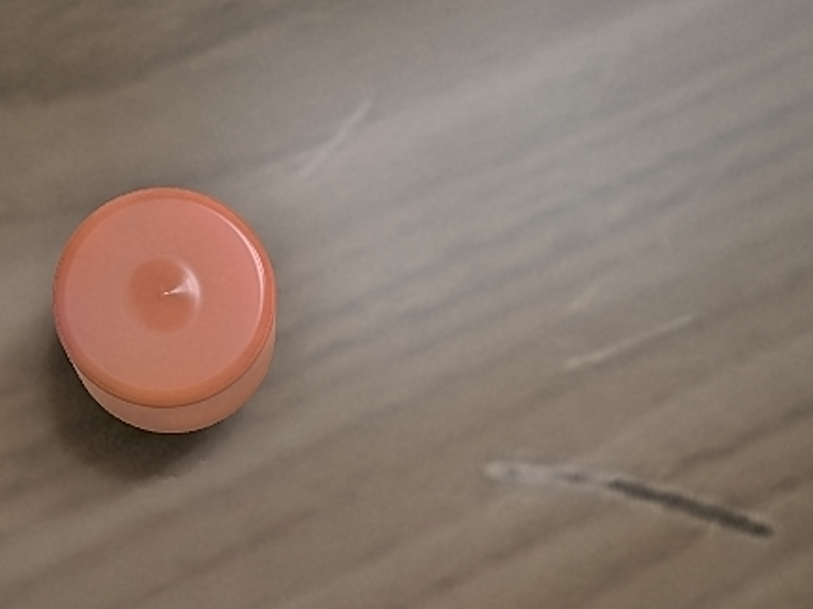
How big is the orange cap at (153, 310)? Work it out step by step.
Physical size ≈ 2.6 cm
Opposite edges: (52, 310), (274, 310)
Apparent size = 274 - 52 = 222 px
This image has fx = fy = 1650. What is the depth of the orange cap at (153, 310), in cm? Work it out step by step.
Distance = focal length × physical size / apparent size = 1650 × 2.6 / 222 = 19.3 cm
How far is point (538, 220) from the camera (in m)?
0.219
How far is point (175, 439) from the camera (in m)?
0.216
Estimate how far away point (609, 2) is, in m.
0.223
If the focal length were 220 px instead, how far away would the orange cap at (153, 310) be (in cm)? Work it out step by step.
Distance = focal length × physical size / apparent size = 220 × 2.6 / 222 = 2.6 cm
